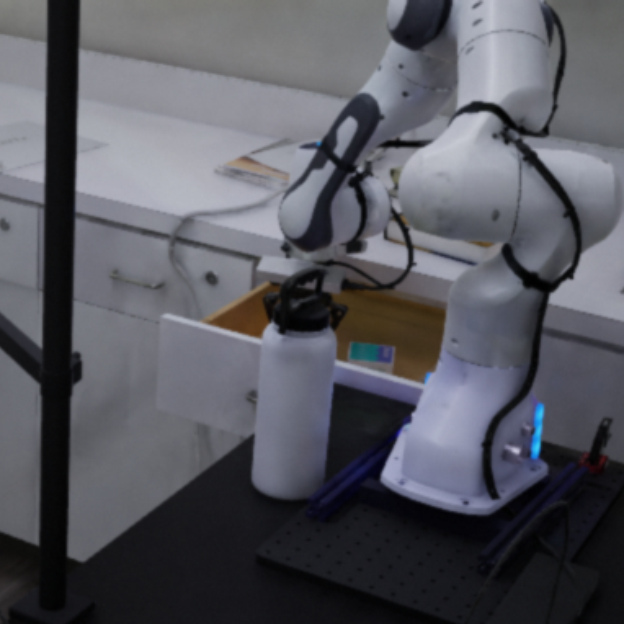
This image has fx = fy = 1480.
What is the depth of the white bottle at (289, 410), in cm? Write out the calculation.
Actual span ≈ 8.7 cm
Edges: (256, 408), (329, 414)
Span in pixels = √((329 − 256)² + (414 − 408)²) = 73 px
Distance from the camera = focal length × actual span ÷ span in pixels = 1480 × 8.7 ÷ 73 = 176.4 cm
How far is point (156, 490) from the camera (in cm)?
277.8
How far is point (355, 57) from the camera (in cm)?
296.1
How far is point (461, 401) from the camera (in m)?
1.728
